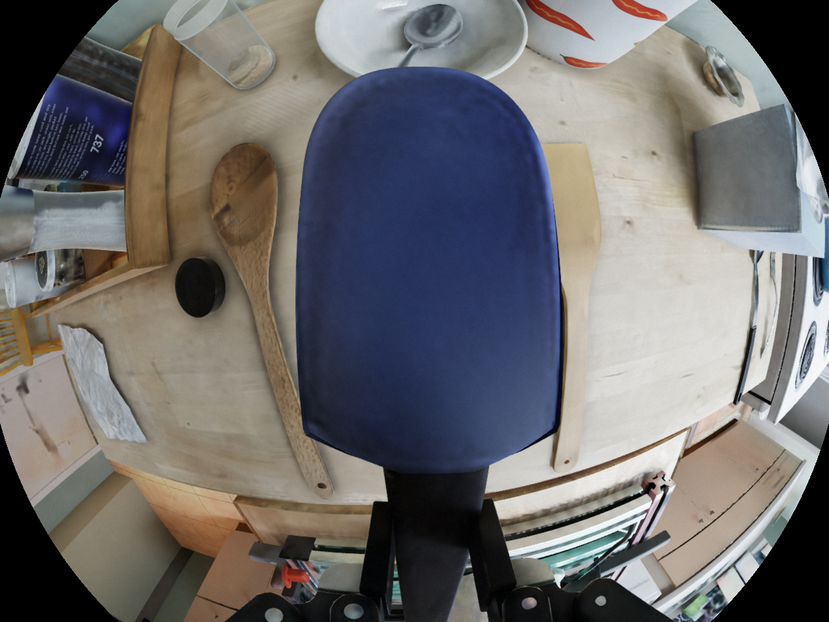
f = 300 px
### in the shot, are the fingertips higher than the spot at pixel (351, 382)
no

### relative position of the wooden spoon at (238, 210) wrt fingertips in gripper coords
left by 144 mm; up by 131 mm; forward by 131 mm

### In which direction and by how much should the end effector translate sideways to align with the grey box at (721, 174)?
right by 293 mm

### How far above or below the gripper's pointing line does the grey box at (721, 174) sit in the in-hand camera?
up by 192 mm

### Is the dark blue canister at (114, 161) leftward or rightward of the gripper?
left

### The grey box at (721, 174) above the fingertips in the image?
yes

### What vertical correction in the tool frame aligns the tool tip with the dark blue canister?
up by 193 mm

